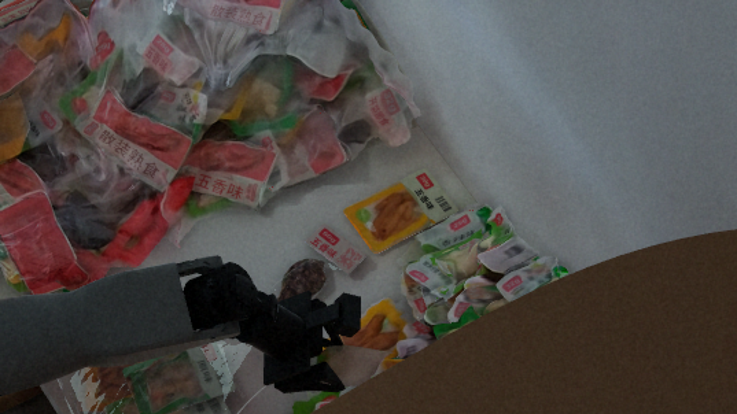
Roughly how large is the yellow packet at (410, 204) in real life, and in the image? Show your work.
Real span ~ 12.8 cm
Endpoints: (358, 232), (443, 188)
Span in pixels = sqrt((443 - 358)**2 + (232 - 188)**2) = 96 px
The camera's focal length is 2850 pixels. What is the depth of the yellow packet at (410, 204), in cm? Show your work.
Depth = focal length * real span / span in pixels = 2850 * 12.8 / 96 = 380.0 cm
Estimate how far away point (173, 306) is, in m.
3.17
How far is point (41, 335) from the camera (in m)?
3.12
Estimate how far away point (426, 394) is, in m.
2.69
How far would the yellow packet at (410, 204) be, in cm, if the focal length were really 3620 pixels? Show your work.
Depth = focal length * real span / span in pixels = 3620 * 12.8 / 96 = 482.7 cm
